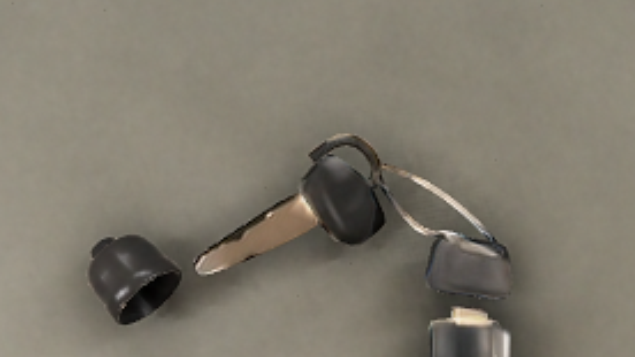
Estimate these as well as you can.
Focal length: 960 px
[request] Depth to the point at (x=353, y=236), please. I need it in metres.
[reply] It's roughly 0.231 m from the lens.
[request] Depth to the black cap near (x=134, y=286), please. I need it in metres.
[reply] It's roughly 0.225 m from the lens.
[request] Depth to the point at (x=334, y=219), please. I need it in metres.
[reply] It's roughly 0.228 m from the lens.
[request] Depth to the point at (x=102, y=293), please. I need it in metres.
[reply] It's roughly 0.229 m from the lens.
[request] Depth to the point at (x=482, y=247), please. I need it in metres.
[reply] It's roughly 0.221 m from the lens.
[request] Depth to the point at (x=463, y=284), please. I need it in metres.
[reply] It's roughly 0.220 m from the lens.
